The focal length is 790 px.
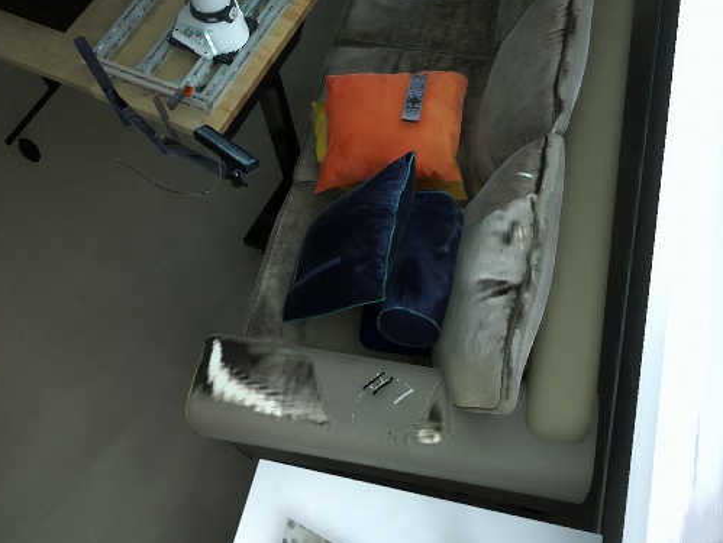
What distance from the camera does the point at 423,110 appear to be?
2.232m

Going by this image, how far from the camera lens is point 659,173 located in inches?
93.19

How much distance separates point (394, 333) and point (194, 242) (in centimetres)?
127.3

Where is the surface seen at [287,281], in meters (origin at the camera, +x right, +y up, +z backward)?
(-0.206, -0.028, -2.211)

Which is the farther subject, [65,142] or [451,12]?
[65,142]

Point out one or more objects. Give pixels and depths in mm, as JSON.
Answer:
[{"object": "dark blue cushion", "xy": [380, 326], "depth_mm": 1913}, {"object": "dark blue pillow", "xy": [355, 235], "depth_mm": 1926}, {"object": "orange pillow", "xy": [368, 138], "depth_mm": 2201}, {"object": "grey remote controller", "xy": [418, 77], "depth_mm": 2283}]

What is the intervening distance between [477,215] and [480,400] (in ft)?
1.653

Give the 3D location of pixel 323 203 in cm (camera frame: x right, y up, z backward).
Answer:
(-11.1, 20.2, -234.9)

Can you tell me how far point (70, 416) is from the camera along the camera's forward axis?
2.662 m

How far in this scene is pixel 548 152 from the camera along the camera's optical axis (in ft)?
6.087

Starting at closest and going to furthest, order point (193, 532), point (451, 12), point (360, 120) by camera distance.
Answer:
point (360, 120) → point (193, 532) → point (451, 12)

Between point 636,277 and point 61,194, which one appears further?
point 61,194

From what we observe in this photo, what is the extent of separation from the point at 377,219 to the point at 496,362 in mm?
502

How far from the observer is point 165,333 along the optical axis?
2.769 m

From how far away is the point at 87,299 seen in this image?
286.9 centimetres

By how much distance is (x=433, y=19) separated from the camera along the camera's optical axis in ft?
8.743

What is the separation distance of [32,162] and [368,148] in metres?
1.659

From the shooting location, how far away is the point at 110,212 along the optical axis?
3039 millimetres
